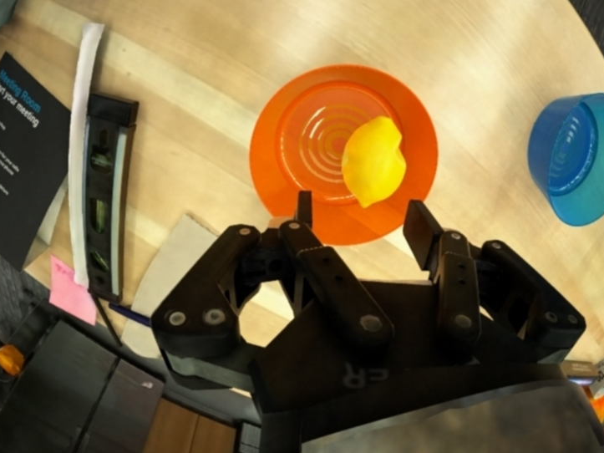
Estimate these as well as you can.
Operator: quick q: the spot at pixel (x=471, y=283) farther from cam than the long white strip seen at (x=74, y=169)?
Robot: No.
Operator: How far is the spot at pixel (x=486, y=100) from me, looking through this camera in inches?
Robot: The depth of the spot at pixel (x=486, y=100) is 8.2in.
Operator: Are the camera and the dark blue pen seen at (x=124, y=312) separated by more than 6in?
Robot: Yes.
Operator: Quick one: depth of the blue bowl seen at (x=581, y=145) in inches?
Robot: The blue bowl seen at (x=581, y=145) is at a depth of 8.4in.
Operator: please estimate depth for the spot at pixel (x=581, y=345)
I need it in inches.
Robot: The spot at pixel (x=581, y=345) appears at a camera distance of 14.6in.
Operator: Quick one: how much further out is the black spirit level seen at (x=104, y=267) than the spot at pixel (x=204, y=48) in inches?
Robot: From the viewpoint, the black spirit level seen at (x=104, y=267) is farther than the spot at pixel (x=204, y=48) by approximately 3.2in.
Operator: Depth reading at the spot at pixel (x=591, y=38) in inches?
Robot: Along the camera's viewing axis, the spot at pixel (x=591, y=38) is 6.5in out.
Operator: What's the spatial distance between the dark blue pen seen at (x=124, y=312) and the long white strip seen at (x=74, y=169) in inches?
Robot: In the real scene, the dark blue pen seen at (x=124, y=312) and the long white strip seen at (x=74, y=169) are separated by 6.8in, point to point.
